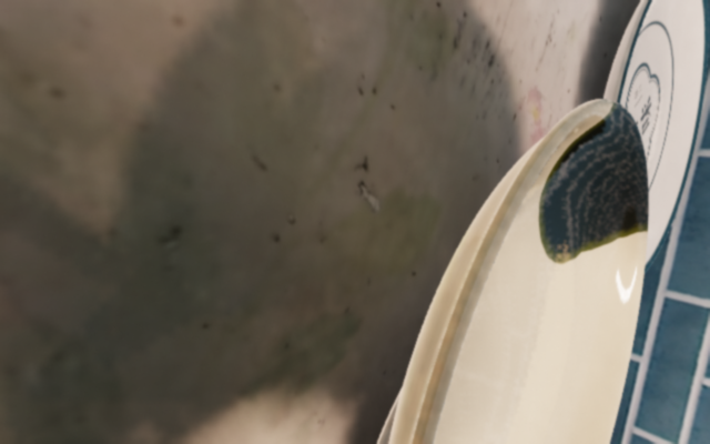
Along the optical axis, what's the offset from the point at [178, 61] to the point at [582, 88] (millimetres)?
142

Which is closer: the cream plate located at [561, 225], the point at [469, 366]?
point at [469, 366]

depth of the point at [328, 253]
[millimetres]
131

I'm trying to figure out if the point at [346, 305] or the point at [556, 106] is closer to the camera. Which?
point at [346, 305]

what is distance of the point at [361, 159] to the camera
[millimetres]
133

